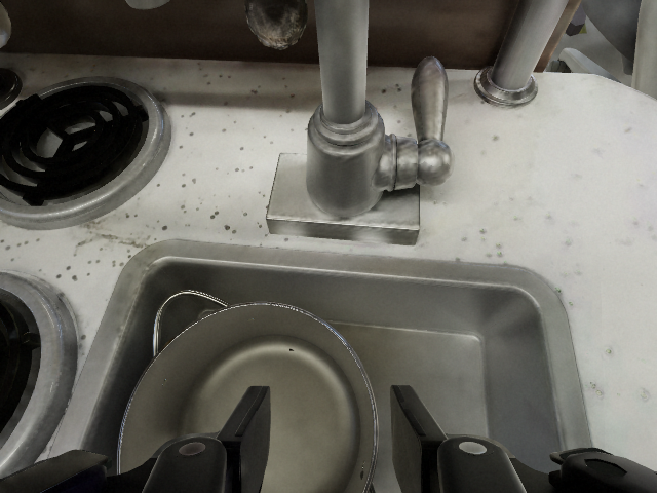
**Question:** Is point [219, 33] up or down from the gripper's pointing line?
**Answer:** up

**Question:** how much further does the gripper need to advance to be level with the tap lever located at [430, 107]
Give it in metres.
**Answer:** 0.080

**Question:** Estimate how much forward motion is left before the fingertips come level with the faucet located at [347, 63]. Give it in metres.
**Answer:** 0.023

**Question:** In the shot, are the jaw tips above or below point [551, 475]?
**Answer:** above

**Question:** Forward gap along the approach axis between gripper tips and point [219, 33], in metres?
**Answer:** 0.165

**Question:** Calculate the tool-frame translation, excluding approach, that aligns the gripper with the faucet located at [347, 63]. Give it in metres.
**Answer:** right 0.007 and up 0.124

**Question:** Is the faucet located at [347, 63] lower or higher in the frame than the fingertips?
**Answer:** higher

